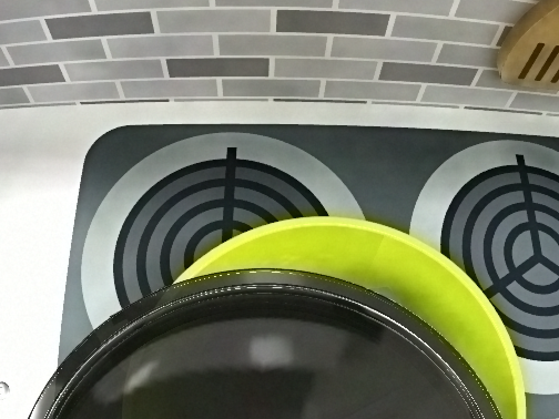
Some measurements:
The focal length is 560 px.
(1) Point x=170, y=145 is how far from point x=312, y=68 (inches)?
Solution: 2.7 in
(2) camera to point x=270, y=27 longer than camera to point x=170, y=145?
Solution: no
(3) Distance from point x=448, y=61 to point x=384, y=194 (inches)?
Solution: 2.5 in
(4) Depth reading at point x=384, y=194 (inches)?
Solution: 9.2 in
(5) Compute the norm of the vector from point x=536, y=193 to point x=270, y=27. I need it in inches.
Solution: 5.4 in
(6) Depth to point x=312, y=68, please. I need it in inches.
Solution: 9.1 in
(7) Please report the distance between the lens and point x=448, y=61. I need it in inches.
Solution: 8.8 in
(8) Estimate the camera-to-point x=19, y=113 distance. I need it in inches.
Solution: 9.7 in
